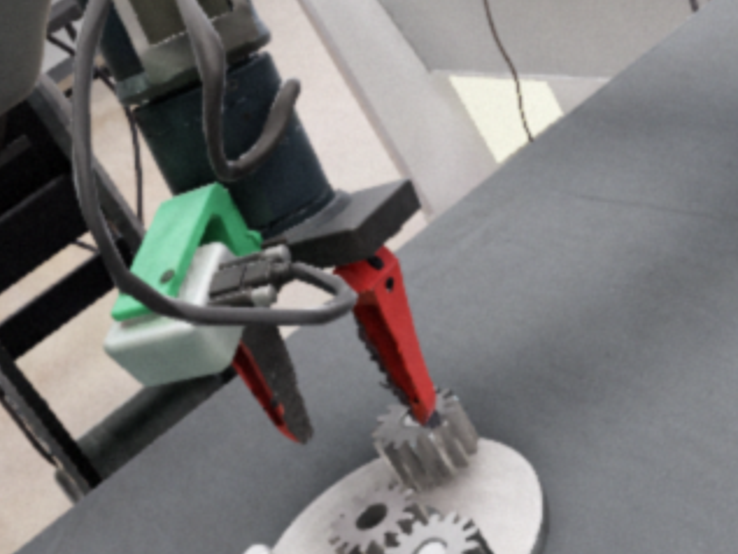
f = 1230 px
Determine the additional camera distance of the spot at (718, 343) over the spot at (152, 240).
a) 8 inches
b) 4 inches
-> b
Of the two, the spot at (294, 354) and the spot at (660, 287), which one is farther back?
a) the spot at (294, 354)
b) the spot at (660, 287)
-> a
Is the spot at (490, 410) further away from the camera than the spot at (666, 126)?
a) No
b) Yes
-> a
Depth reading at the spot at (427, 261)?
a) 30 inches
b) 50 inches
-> a
